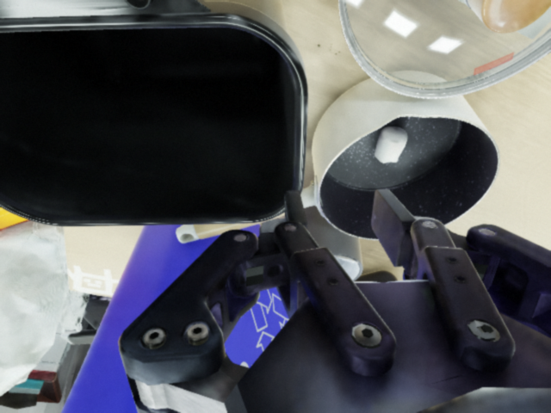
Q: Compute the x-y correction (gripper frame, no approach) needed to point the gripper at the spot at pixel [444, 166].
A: right by 16.7 cm; down by 4.8 cm
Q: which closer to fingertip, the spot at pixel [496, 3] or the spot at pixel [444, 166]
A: the spot at pixel [496, 3]
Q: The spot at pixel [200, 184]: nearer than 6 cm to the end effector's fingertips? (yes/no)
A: no
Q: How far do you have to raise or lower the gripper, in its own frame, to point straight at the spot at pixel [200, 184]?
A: down by 1.4 cm
